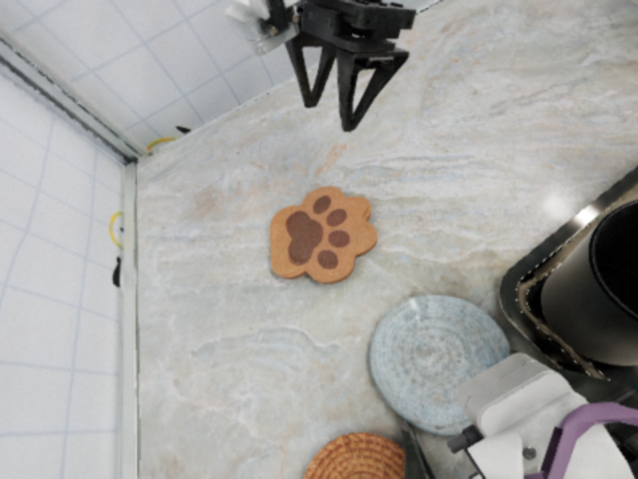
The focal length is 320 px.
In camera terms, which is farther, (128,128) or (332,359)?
(128,128)

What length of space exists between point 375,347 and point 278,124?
1.112 ft

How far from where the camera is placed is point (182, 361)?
1.116ft

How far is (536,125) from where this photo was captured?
33.4 centimetres

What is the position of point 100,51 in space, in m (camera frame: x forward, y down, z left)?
(0.455, -0.273, 0.319)

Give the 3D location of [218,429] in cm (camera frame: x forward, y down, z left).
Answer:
(29.7, 17.9, 9.5)

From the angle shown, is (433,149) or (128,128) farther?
(128,128)

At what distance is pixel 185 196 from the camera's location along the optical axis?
17.96 inches

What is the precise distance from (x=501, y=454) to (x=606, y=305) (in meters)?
0.11

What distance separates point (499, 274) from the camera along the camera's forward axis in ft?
0.92

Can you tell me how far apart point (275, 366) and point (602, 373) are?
25.9 cm

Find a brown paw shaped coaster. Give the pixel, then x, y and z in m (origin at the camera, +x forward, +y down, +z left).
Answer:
(338, 218), at (0.350, -0.023, -0.020)

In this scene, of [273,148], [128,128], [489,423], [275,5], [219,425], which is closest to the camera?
[489,423]

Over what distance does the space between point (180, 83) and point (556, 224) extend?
1.845 feet

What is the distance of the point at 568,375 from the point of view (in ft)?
0.65

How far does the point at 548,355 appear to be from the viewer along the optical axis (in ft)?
0.77

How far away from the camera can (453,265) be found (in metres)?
0.30

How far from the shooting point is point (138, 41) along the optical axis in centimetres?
46.1
